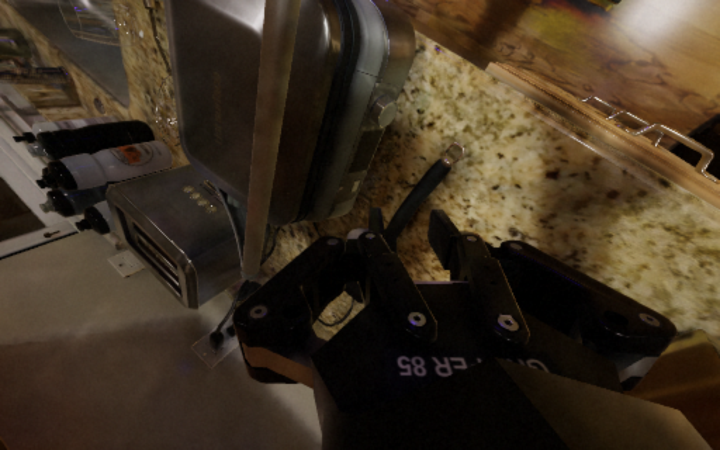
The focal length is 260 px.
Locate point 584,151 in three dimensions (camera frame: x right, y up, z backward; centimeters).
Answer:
(22.6, 7.4, -26.6)

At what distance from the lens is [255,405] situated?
0.544 m

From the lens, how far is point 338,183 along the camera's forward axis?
35.9cm

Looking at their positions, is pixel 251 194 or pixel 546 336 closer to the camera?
pixel 546 336

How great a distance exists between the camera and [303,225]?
1.802ft

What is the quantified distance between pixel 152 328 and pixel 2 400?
0.664 ft

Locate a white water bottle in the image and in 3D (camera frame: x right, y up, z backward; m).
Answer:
[149,156], at (-0.528, 0.171, -0.662)

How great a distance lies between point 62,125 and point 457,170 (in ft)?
3.224

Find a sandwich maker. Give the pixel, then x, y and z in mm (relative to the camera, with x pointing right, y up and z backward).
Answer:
(307, 101), at (-52, 121, -260)

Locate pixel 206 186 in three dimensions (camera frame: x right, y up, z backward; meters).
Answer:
(-0.335, 0.084, -0.574)

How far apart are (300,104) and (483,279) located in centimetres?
24.3

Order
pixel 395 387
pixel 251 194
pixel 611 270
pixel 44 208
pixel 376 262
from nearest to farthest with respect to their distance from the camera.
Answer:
1. pixel 395 387
2. pixel 376 262
3. pixel 251 194
4. pixel 611 270
5. pixel 44 208

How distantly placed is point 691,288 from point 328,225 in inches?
18.50

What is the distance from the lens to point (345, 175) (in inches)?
13.82

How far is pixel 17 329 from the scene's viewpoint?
48.7cm

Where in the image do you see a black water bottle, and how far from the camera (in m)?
(104, 135), 0.624 m

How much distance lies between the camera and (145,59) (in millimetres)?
584

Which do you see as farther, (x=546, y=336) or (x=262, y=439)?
(x=262, y=439)

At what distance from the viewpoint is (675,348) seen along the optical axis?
284 millimetres

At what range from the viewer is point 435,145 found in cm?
33.9
